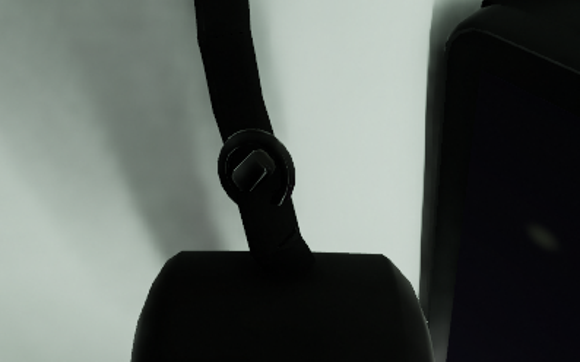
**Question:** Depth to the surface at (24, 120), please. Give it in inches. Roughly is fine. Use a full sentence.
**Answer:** From where the picture was taken, the surface at (24, 120) is about 6 inches away.

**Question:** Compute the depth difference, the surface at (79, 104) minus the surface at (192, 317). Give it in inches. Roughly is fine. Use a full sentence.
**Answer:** Subtracting the depth of the surface at (192, 317) from that of the surface at (79, 104) gives 3 inches.

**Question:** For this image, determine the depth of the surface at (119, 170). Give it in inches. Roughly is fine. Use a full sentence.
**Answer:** From where the picture was taken, the surface at (119, 170) is about 7 inches away.

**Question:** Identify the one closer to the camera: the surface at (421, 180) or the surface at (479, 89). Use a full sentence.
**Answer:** Between the surface at (479, 89) and the surface at (421, 180), the nearer to the camera turns out to be the surface at (479, 89).

